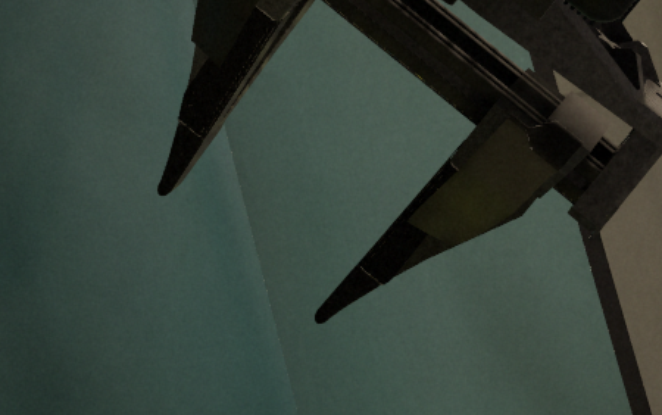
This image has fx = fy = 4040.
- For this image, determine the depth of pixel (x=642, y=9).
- About 8.2 feet.
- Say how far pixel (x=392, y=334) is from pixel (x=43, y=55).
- About 0.6 feet.
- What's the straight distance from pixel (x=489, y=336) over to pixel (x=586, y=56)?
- About 1.5 feet.
